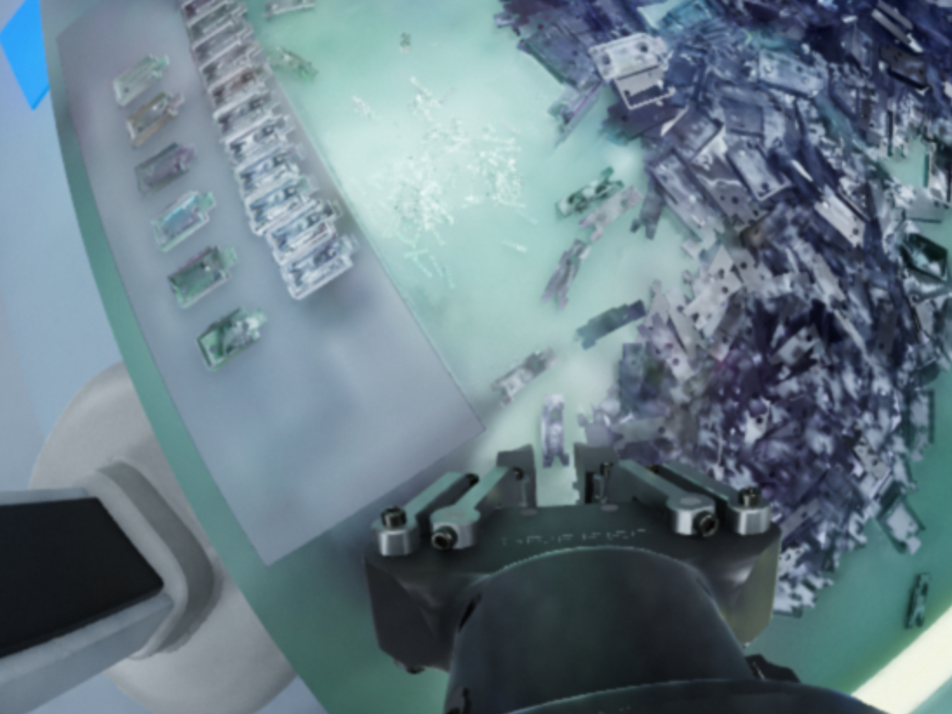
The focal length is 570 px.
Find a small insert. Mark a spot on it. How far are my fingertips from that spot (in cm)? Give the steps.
Where the fingertips would meet: at (551, 449), depth ≈ 23.1 cm
Small insert: at (549, 441), depth ≈ 24.4 cm
Forward = object depth - fingertip depth = 24.4 - 23.1 = 1.3 cm
Right of the fingertips ≈ -0.1 cm
Down from the fingertips ≈ -0.1 cm
Distance = √(forward² + right² + down²) = √(1.3² + (-0.1)² + (-0.1)²) = 1.3 cm
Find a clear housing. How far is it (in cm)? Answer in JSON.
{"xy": [296, 222], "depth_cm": 24.7}
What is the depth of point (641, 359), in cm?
25.1
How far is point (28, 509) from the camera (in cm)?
42.1
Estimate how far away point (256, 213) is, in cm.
25.1
